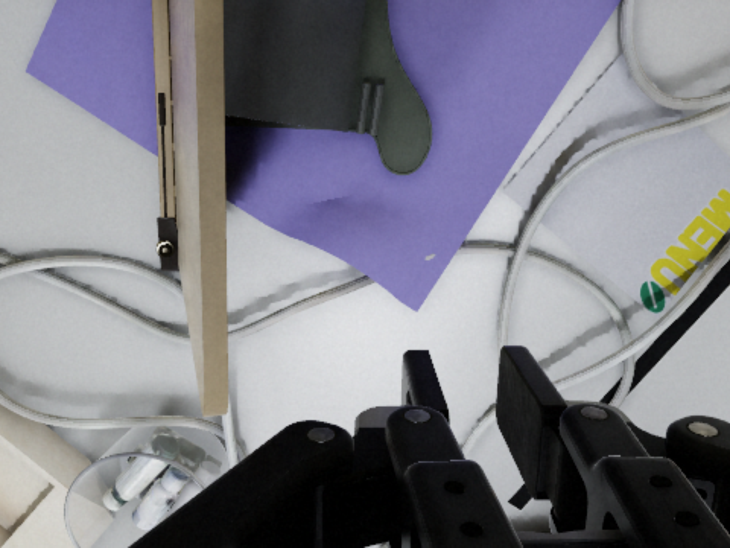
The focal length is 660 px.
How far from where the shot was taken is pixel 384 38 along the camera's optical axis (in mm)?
446

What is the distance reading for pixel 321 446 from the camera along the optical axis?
115 millimetres

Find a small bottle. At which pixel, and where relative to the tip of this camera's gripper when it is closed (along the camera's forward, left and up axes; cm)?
(158, 495), offset (34.4, 18.6, -14.4)

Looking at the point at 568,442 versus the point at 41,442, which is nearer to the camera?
the point at 568,442

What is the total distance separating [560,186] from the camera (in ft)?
1.462

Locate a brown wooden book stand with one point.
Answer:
[195,64]

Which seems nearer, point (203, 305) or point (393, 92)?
point (203, 305)

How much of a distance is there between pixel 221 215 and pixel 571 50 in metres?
0.311

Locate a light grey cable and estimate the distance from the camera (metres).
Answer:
(636, 73), 0.431 metres

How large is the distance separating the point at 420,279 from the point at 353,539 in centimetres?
37.4

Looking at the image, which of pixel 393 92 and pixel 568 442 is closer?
pixel 568 442

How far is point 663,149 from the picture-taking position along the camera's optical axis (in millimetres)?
463

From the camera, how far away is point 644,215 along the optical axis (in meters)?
0.477

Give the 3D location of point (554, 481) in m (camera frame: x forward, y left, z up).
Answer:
(0.131, -0.038, -0.041)

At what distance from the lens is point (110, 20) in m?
0.454

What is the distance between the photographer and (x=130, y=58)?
461mm

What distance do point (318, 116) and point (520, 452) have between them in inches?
12.19

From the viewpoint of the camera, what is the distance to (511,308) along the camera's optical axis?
0.505 metres

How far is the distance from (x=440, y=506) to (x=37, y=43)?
1.586 feet

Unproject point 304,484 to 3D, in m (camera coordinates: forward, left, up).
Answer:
(0.108, 0.010, -0.035)
